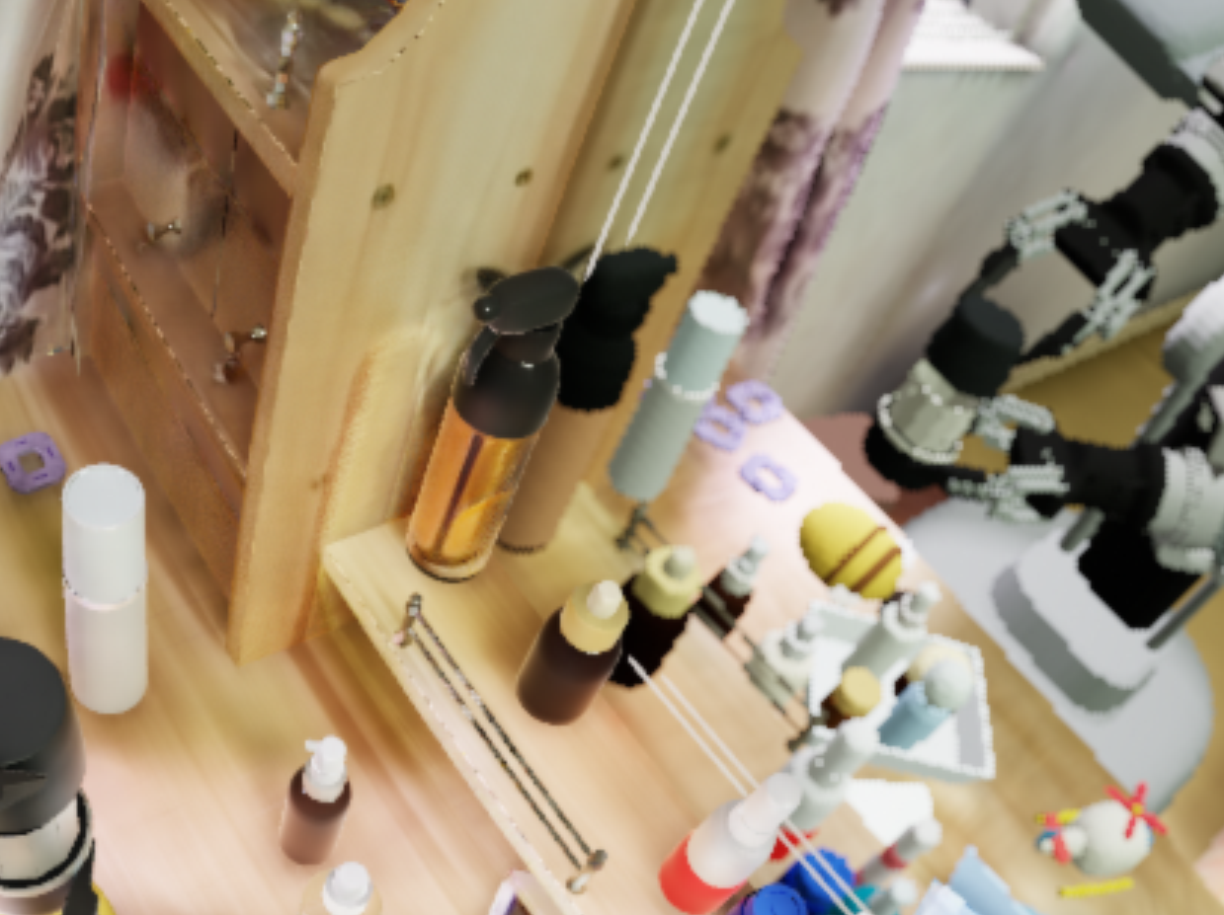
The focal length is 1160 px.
Measured across, the orange black pump bottle at (x=469, y=442) comes to 4.8 centimeters.
The distance separating the red-based bottle at (x=715, y=857) and the orange black pump bottle at (x=469, y=442) is roughly 23.4 centimeters.
The red-based bottle at (x=715, y=857) appears at a camera distance of 51.4 centimeters.
